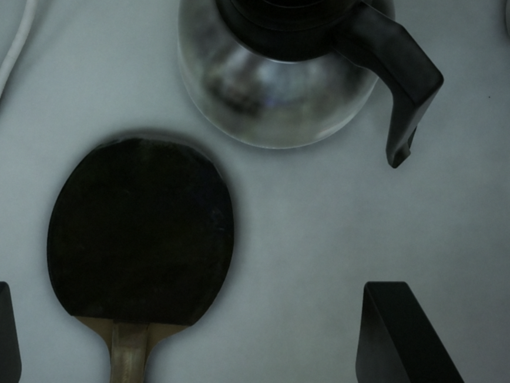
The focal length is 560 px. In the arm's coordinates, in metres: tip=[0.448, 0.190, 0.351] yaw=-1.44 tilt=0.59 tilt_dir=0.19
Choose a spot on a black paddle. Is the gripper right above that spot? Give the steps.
Black paddle: pixel (143, 236)
Spot straight below the gripper: (221, 289)
Gap right in the image: about -0.062 m
Gap up in the image: about 0.041 m
Image right, in the arm's axes = (cos(yaw), sin(yaw)) = (cos(-1.44), sin(-1.44)) = (0.130, -0.991)
Image up, in the arm's axes = (-sin(yaw), cos(yaw)) = (0.991, 0.130)
Move = gap right * image right + gap up * image up = -0.062 * (0.130, -0.991) + 0.041 * (0.991, 0.130) = (0.033, 0.067) m
New position = tip + move = (0.448, 0.190) + (0.033, 0.067) = (0.481, 0.257) m
Distance to move = sqrt(0.033^2 + 0.067^2) = 0.075 m
Lined up (within 0.02 m)? 0.075 >= 0.02, so no
